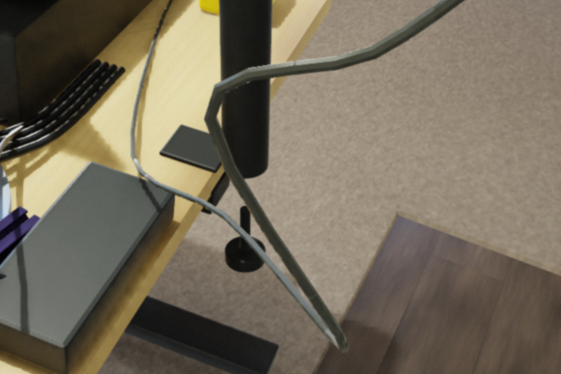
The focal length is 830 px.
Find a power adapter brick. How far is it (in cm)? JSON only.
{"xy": [74, 287], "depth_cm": 57.8}
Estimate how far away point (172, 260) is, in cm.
166.8
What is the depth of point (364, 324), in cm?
158.7
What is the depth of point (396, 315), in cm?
160.9
